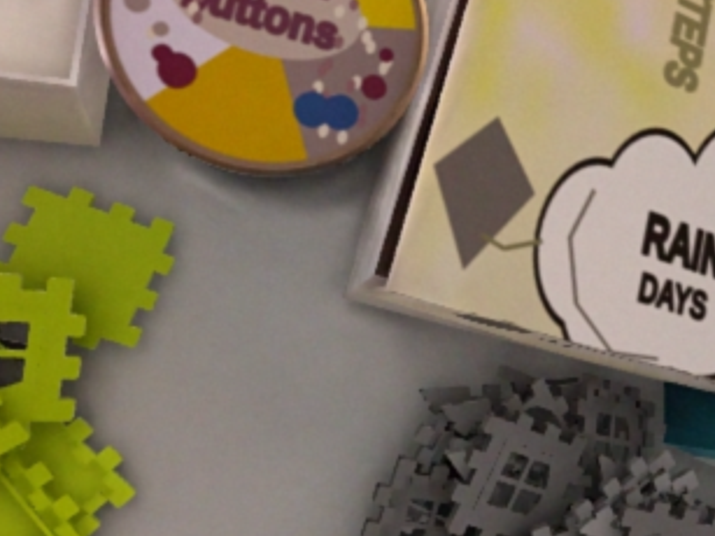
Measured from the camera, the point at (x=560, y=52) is 0.207 m away.
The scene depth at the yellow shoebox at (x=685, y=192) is 0.209 m.
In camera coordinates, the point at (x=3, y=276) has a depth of 0.246 m.
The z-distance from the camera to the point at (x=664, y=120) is 0.210 m.
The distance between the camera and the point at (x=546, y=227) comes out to 0.200 m.
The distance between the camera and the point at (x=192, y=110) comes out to 0.239 m.
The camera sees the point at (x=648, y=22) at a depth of 0.213 m.
